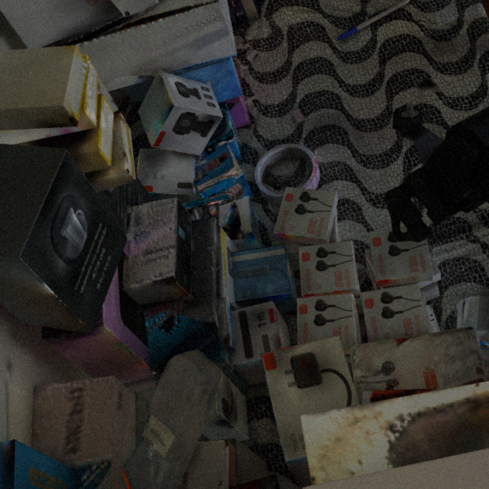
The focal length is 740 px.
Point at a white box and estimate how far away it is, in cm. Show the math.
Pixel: (166, 107)
Edge pixels: (141, 104), (216, 126)
Apparent size = √((216 - 141)² + (126 - 104)²) = 78 px
Real size ≈ 12.1 cm
Depth = focal length × real size / apparent size = 740 × 12.1 / 78 = 114.8 cm
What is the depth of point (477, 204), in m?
0.83
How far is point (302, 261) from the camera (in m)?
1.00
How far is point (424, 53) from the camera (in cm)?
122.8
